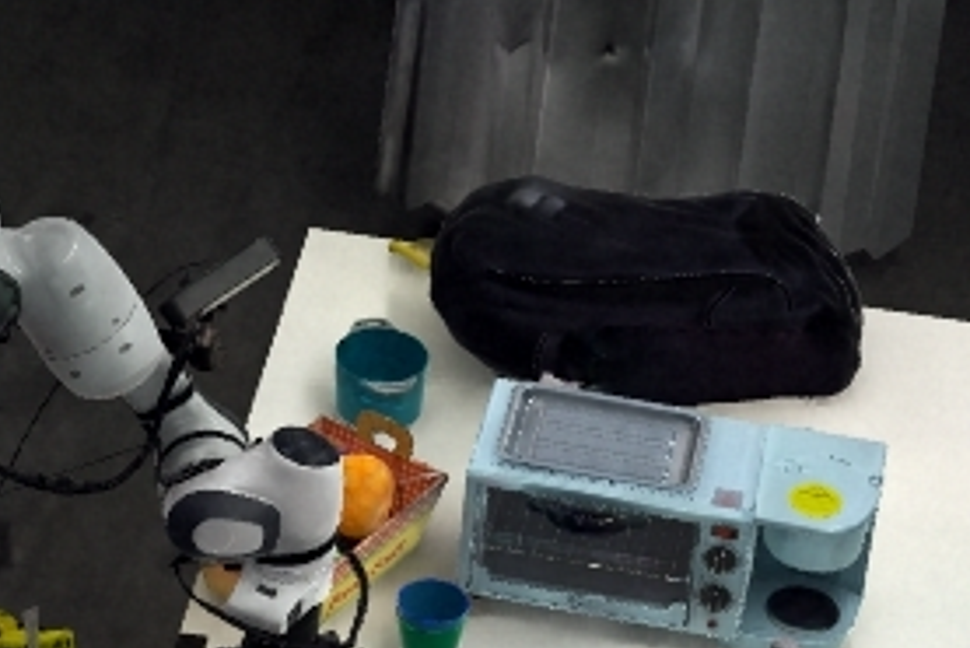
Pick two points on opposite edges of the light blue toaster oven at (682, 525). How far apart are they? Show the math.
Real size ≈ 45.4 cm
Opposite edges: (466, 487), (868, 558)
Size in the image = √((868 - 466)² + (558 - 487)²) = 408 px
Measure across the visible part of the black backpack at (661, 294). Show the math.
Real size ≈ 54.0 cm
Opposite edges: (431, 279), (860, 307)
Size in the image = √((860 - 431)² + (307 - 279)²) = 430 px
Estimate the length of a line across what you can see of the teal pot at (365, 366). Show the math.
Real size ≈ 10.7 cm
Opposite edges: (337, 373), (427, 373)
Size in the image = 427 - 337 = 90 px
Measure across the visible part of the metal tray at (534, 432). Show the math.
Real size ≈ 22.7 cm
Opposite edges: (504, 418), (703, 454)
Size in the image = √((703 - 504)² + (454 - 418)²) = 202 px
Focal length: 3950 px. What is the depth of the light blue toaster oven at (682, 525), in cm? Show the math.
Depth = focal length · real size / size in the image = 3950 · 45.4 / 408 = 439.5 cm
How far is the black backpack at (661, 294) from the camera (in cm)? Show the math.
Depth = focal length · real size / size in the image = 3950 · 54.0 / 430 = 496.0 cm
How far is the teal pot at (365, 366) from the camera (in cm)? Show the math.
Depth = focal length · real size / size in the image = 3950 · 10.7 / 90 = 469.6 cm
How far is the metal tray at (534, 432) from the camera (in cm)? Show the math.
Depth = focal length · real size / size in the image = 3950 · 22.7 / 202 = 443.9 cm
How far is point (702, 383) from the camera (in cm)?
481.6
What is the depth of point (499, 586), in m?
4.457
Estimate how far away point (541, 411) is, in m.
4.464
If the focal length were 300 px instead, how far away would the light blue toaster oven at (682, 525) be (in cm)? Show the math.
Depth = focal length · real size / size in the image = 300 · 45.4 / 408 = 33.4 cm
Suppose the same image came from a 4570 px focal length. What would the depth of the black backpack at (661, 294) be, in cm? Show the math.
Depth = focal length · real size / size in the image = 4570 · 54.0 / 430 = 573.9 cm
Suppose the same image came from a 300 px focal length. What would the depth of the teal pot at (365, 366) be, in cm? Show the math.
Depth = focal length · real size / size in the image = 300 · 10.7 / 90 = 35.7 cm
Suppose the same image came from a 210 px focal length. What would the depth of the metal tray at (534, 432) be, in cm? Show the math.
Depth = focal length · real size / size in the image = 210 · 22.7 / 202 = 23.6 cm
